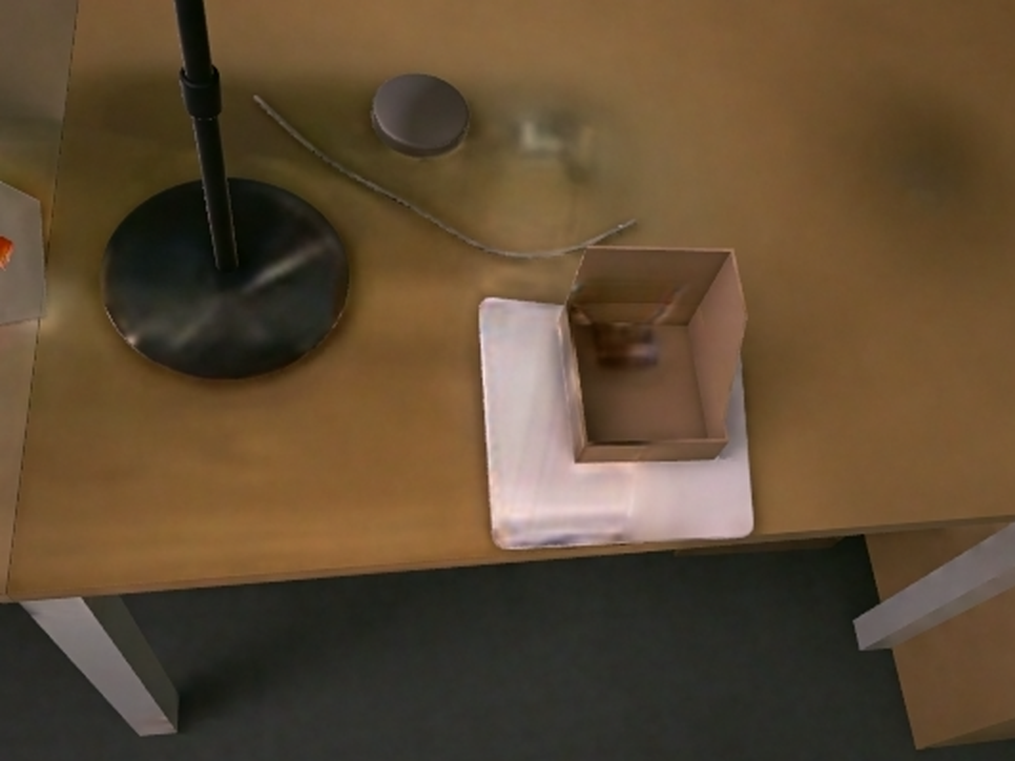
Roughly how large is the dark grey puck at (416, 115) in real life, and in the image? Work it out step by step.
Actual size ≈ 9.4 cm
Edge pixels: (372, 115), (468, 115)
Size in the image = 468 - 372 = 96 px
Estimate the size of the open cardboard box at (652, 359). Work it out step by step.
Actual size ≈ 18.7 cm
Edge pixels: (652, 246), (652, 461)
Size in the image = 461 - 246 = 215 px
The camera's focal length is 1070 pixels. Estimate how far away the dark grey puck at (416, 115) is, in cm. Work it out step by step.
Distance from the camera = focal length · actual size / size in the image = 1070 · 9.4 / 96 = 104.8 cm
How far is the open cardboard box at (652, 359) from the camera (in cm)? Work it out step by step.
Distance from the camera = focal length · actual size / size in the image = 1070 · 18.7 / 215 = 93.1 cm
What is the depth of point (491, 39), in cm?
114.9
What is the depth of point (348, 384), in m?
0.927
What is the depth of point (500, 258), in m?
1.023
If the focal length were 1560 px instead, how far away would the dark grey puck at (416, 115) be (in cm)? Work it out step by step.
Distance from the camera = focal length · actual size / size in the image = 1560 · 9.4 / 96 = 152.8 cm
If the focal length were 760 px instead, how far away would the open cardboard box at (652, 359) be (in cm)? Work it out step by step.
Distance from the camera = focal length · actual size / size in the image = 760 · 18.7 / 215 = 66.1 cm
